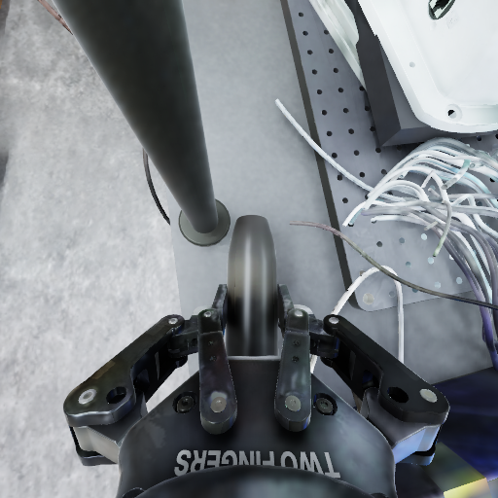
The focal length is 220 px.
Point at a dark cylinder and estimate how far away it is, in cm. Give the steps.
Pixel: (248, 333)
Opposite edges: (226, 285), (277, 285)
Span in the image = 277 - 226 = 51 px
Physical span ≈ 3.6 cm
Depth = focal length × physical span / span in the image = 220 × 3.6 / 51 = 15.5 cm
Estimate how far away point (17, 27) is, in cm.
116.6
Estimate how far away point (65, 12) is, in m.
0.04
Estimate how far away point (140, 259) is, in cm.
108.7
